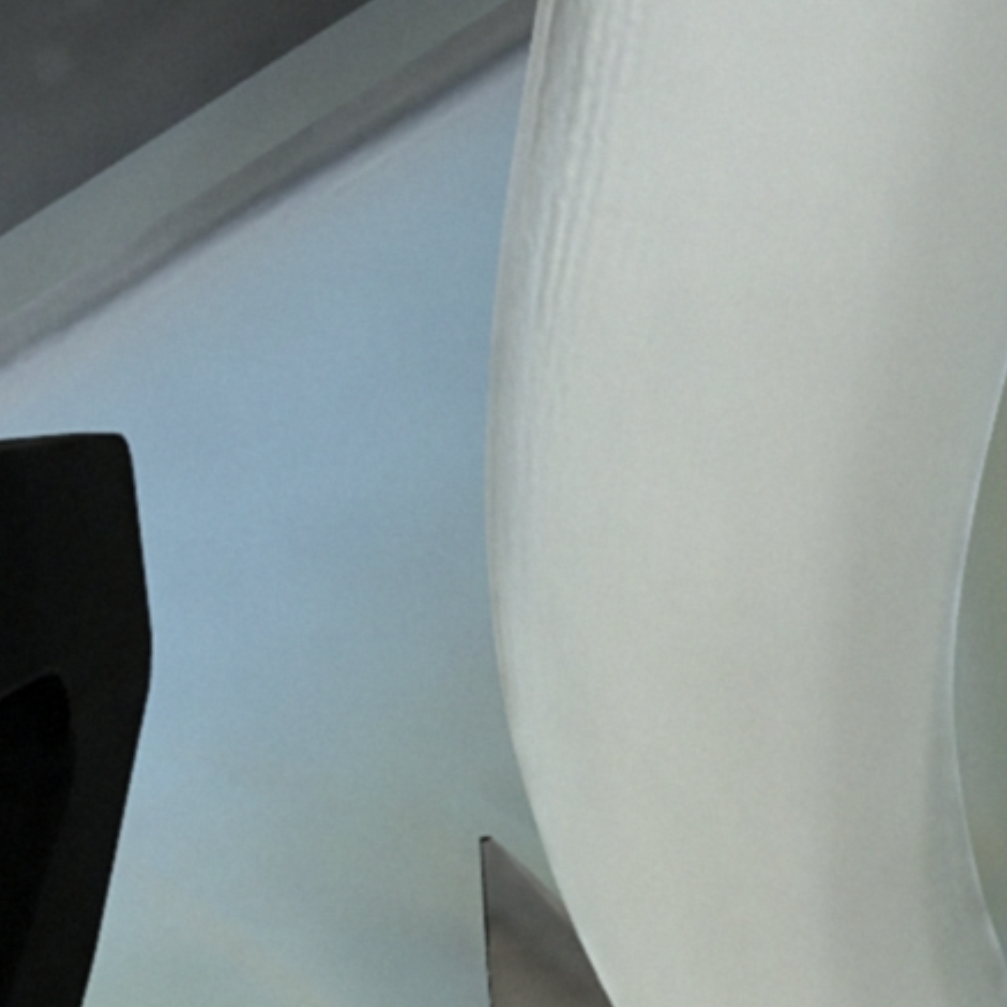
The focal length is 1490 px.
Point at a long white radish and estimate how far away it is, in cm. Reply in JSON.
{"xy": [876, 91], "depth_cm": 9.8}
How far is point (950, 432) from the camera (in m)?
0.116
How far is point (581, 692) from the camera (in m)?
0.132
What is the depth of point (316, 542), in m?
0.162
